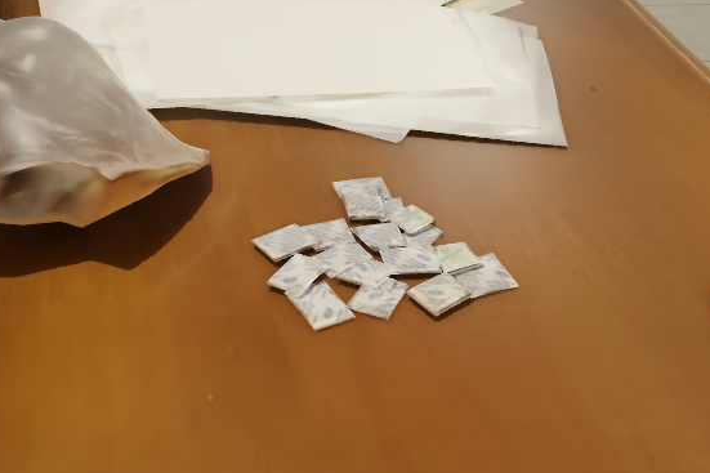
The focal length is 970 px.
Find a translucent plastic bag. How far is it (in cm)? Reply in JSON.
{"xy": [19, 88], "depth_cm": 60.3}
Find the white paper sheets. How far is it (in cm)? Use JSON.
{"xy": [179, 31], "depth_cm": 86.6}
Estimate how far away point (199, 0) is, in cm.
93.0
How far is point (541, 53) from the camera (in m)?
0.959
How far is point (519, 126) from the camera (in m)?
0.834
